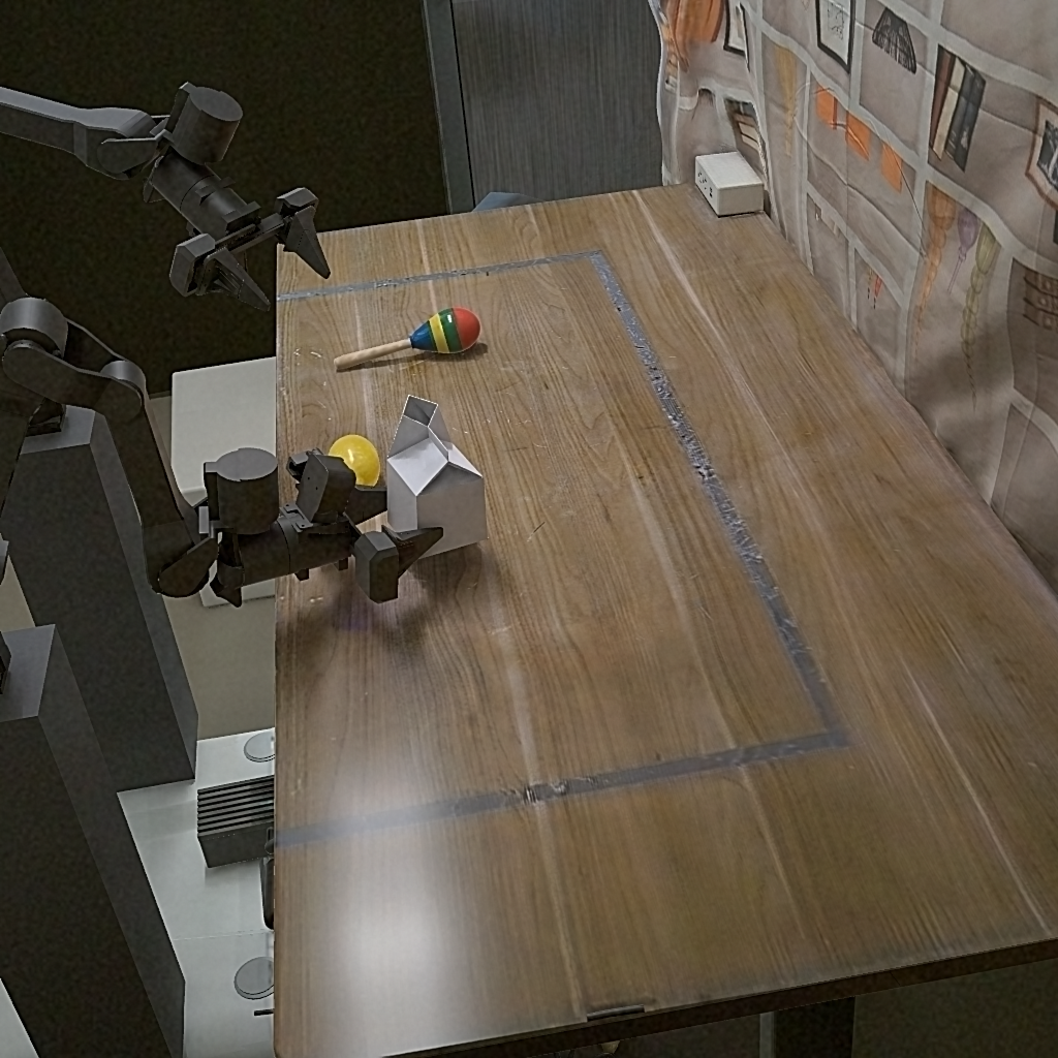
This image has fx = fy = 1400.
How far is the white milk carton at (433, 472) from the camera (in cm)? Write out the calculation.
Actual size ≈ 15.3 cm
Edge pixels: (428, 400), (439, 552)
Size in pixels = sqrt((439 - 428)^2 + (552 - 400)^2) = 152 px
Depth = focal length * actual size / size in pixels = 1400 * 15.3 / 152 = 140.9 cm
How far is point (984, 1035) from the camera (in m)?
1.916
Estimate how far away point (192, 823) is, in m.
2.018
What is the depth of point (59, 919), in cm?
146.8
